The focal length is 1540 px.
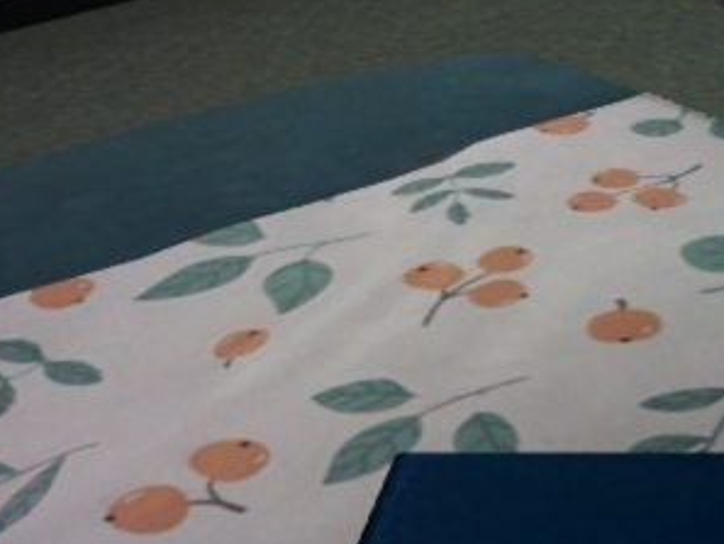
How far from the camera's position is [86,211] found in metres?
0.674

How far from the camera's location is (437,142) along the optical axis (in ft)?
2.274

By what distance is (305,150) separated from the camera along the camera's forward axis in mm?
707

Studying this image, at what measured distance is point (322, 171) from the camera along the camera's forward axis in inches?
26.73

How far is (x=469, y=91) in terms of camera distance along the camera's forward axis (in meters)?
0.752

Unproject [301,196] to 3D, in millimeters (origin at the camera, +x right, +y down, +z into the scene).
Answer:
(-26, -32, 657)

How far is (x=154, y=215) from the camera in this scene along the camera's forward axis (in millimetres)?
659

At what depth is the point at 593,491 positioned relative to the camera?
0.363m

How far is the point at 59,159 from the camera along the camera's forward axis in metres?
0.738

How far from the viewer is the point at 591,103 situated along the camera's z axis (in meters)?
0.713

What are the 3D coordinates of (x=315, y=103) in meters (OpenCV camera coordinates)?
(-0.023, -0.083, 0.765)
